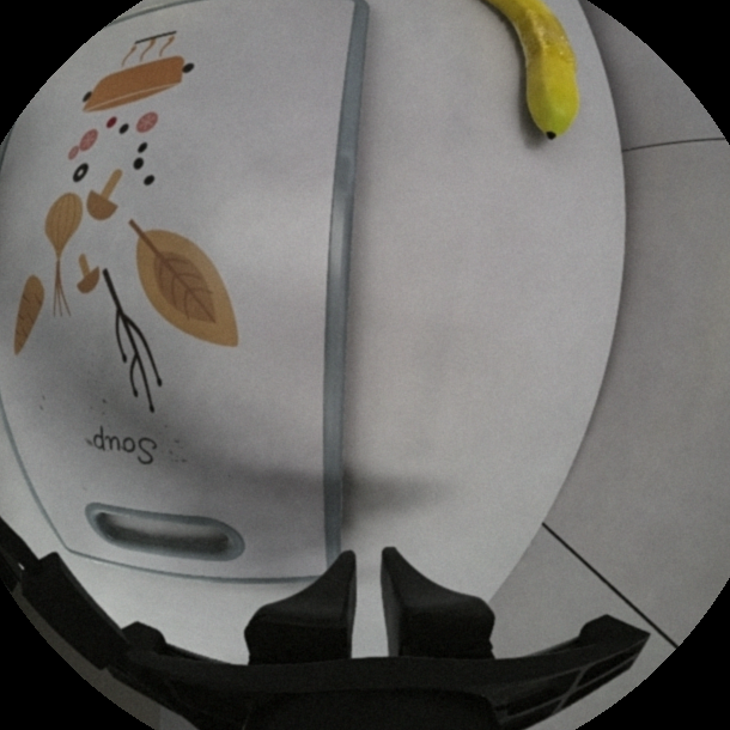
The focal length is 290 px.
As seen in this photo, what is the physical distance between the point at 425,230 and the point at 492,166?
0.202 feet

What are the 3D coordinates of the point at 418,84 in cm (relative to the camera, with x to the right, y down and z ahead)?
(2.8, -14.9, 10.2)

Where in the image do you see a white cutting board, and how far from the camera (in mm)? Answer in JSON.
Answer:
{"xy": [162, 290], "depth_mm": 94}

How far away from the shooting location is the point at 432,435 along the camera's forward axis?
0.158 metres

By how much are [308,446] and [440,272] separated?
0.104 metres

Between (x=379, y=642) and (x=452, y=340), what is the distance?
0.349 m

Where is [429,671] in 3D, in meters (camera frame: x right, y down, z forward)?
(0.012, 0.057, 0.032)

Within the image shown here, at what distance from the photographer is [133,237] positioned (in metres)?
0.085

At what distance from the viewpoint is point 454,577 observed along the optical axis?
0.214 metres

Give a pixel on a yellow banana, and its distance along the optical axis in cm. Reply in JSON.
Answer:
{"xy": [558, 92], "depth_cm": 8.7}

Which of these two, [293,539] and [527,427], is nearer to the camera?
[293,539]

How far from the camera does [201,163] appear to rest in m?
0.084

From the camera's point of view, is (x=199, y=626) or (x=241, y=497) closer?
(x=241, y=497)

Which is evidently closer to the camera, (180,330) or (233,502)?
(180,330)

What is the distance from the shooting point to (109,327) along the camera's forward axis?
0.298 feet

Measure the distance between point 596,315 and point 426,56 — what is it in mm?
212

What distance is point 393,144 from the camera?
0.363 ft

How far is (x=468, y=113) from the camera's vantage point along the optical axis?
0.112 metres

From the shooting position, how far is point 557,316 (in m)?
0.160
